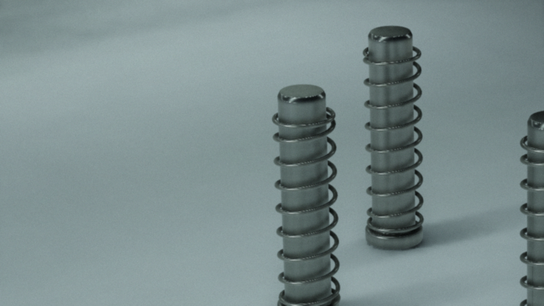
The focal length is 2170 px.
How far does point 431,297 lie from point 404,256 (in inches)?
1.14

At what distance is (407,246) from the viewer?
0.594m

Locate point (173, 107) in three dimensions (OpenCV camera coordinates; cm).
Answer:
(-3.2, -1.5, 71.9)

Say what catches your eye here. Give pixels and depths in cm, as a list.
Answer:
- coil spring (420, 221): 59.5 cm

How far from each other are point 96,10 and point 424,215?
0.835ft

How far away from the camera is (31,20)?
0.826 metres

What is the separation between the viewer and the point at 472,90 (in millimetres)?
724

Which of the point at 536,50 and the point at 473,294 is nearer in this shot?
the point at 473,294

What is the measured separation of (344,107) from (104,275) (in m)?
0.153

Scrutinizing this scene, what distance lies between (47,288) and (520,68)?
0.760 ft

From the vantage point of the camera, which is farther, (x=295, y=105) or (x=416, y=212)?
(x=416, y=212)

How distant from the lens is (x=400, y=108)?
0.582 m

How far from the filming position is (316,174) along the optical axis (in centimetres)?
53.5

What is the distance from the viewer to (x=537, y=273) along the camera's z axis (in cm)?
51.7

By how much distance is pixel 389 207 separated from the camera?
59.2 cm

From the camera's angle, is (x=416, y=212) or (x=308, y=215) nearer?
(x=308, y=215)

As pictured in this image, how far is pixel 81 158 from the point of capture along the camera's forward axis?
67.5 cm

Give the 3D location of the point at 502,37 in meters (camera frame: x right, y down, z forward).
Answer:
(0.083, -0.041, 0.781)
